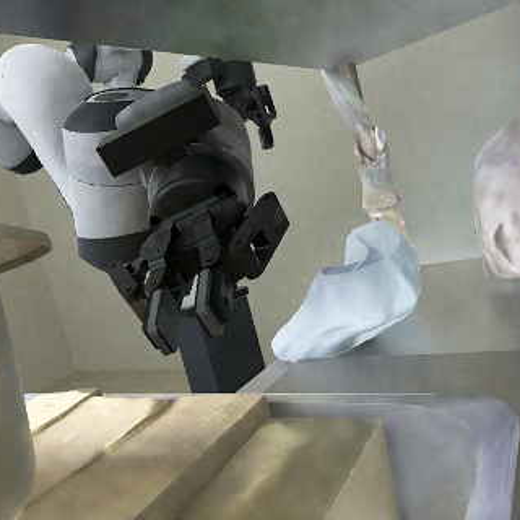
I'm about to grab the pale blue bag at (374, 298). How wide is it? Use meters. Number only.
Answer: 0.11
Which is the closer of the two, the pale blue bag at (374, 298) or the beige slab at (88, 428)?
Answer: beige slab
